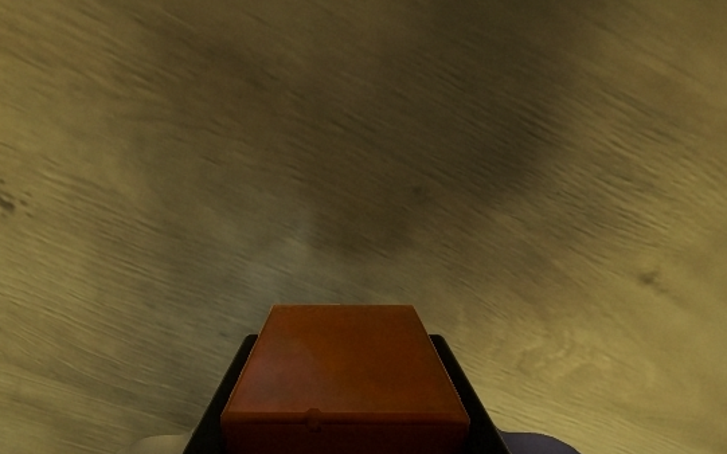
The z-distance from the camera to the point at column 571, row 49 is 13.7 centimetres.
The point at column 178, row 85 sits 12.2 centimetres from the camera.
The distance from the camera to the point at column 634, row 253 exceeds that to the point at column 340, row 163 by 2.6 centimetres.
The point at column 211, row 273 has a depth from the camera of 14.1 centimetres.
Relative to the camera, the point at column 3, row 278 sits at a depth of 13.0 centimetres.
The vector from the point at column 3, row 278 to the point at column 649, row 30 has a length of 30.1 centimetres.
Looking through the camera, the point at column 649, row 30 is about 13.9 centimetres away.
